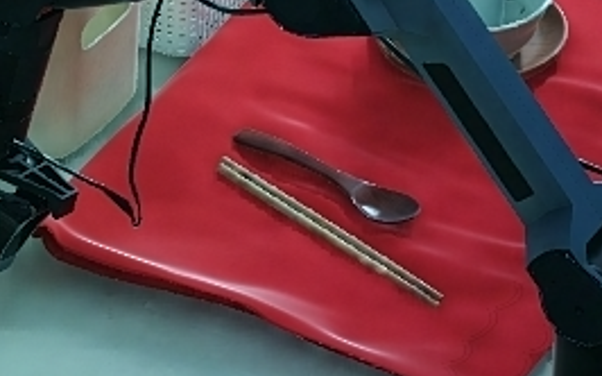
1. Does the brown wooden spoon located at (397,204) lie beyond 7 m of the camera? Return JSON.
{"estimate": false}
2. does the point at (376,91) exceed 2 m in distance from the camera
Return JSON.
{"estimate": true}
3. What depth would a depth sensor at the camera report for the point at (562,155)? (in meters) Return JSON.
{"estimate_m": 3.91}
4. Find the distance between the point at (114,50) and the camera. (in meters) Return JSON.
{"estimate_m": 4.32}
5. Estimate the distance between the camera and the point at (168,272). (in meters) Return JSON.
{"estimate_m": 4.14}
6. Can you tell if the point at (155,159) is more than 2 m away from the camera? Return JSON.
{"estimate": true}
